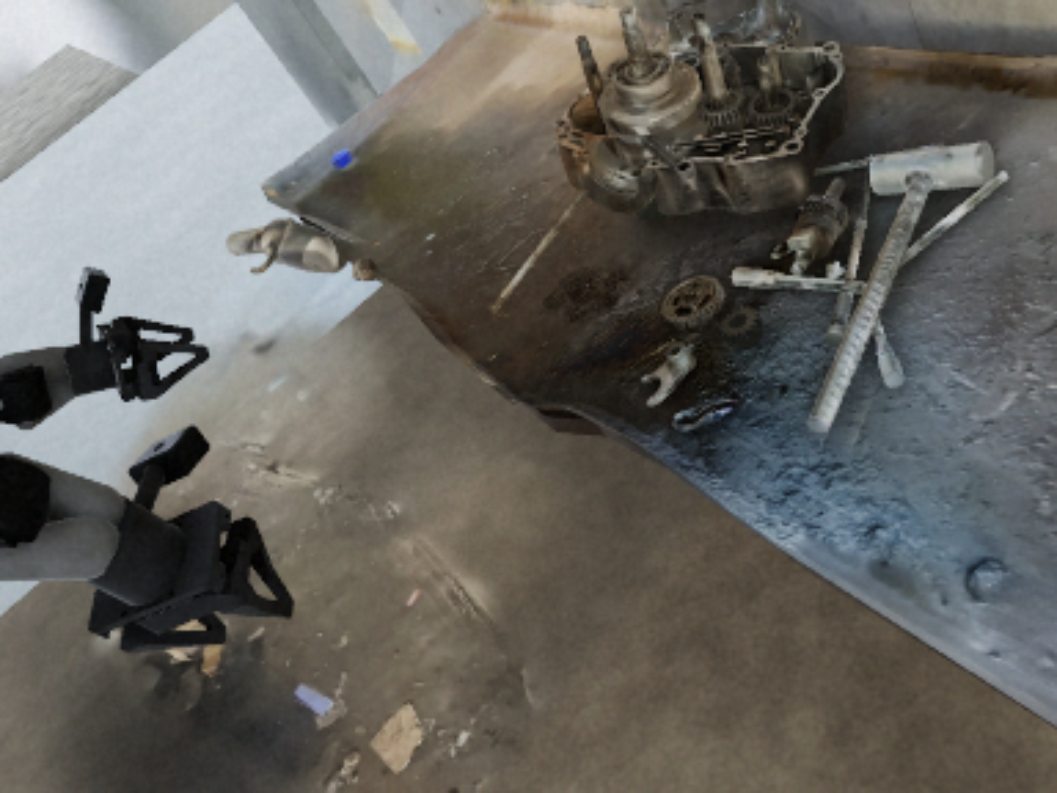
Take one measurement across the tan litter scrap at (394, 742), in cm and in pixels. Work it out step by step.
Actual span ≈ 10.6 cm
Edge pixels: (383, 762), (413, 713)
Span in the image = √((413 − 383)² + (762 − 713)²) = 57 px
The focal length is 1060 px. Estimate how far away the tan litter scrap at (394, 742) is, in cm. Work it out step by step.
Distance from the camera = focal length × actual span ÷ span in the image = 1060 × 10.6 ÷ 57 = 197.1 cm
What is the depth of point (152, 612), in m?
0.677
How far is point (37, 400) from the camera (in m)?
1.116
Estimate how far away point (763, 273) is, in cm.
99.2
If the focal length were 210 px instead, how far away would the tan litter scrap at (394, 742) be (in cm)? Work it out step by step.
Distance from the camera = focal length × actual span ÷ span in the image = 210 × 10.6 ÷ 57 = 39.1 cm
